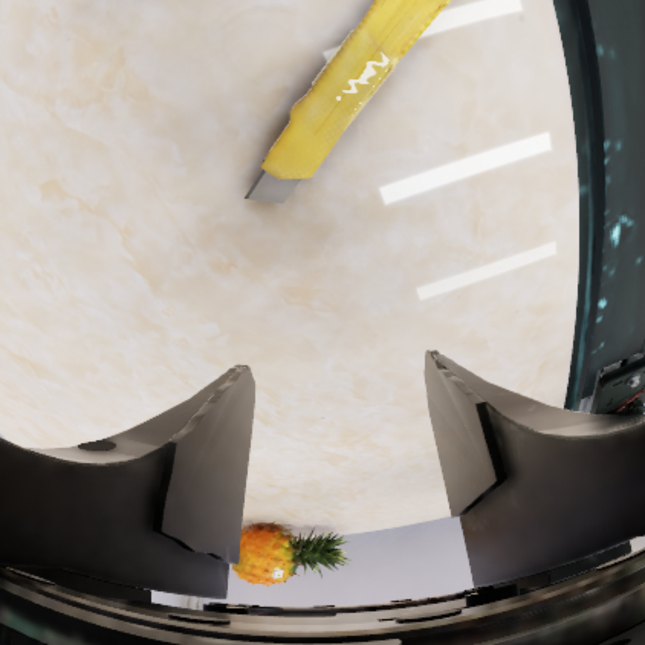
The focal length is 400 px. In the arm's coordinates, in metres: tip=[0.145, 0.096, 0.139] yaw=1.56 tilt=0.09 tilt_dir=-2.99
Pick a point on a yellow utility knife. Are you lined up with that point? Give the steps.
Yellow utility knife: at (419, 0)
Where the gripper would land: (329, 213)
Error right in the picture ≈ 0.042 m
Error up in the picture ≈ 0.104 m
Picture right, in the arm's axes = (cos(yaw), sin(yaw)) = (cos(1.56), sin(1.56)) = (0.011, 1.000)
Picture up, in the arm's axes = (-sin(yaw), cos(yaw)) = (-1.000, 0.011)
Move = error right · picture right + error up · picture up = 0.042 · (0.011, 1.000) + 0.104 · (-1.000, 0.011) = (-0.104, 0.043) m
New position = tip + move = (0.145, 0.096) + (-0.104, 0.043) = (0.041, 0.139) m
Length of the move = √((-0.104)² + 0.043²) = 0.113 m
Lined up (within 0.02 m)? 0.113 ≥ 0.02, so no
